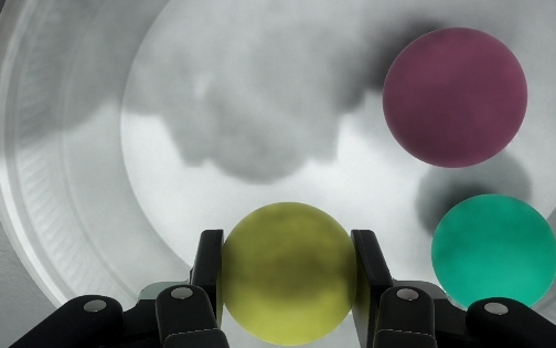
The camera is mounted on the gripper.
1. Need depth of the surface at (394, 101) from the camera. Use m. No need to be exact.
0.19m
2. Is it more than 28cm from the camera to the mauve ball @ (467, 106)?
No
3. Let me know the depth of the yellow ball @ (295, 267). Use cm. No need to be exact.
17cm
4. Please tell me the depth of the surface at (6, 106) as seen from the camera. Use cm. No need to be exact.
19cm
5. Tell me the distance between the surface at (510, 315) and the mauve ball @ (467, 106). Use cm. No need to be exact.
6cm
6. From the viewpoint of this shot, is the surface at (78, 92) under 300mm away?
Yes
